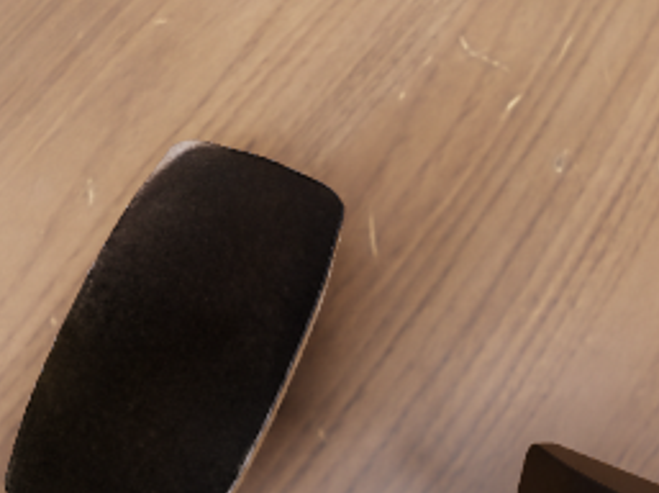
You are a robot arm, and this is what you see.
Looking at the spot at [85, 78] and the black whiteboard eraser at [98, 437], the camera sits closer to the black whiteboard eraser at [98, 437].
The photo places the spot at [278, 93] at a depth of 24.0 cm.
The camera is separated from the spot at [619, 265] by 22.0 cm.
The real-world distance between the black whiteboard eraser at [98, 437] and the spot at [324, 52] is approximately 14.1 cm.
The distance of the spot at [24, 86] from the spot at [8, 283] is about 7.2 cm.
The spot at [8, 283] has a depth from the camera of 22.1 cm.
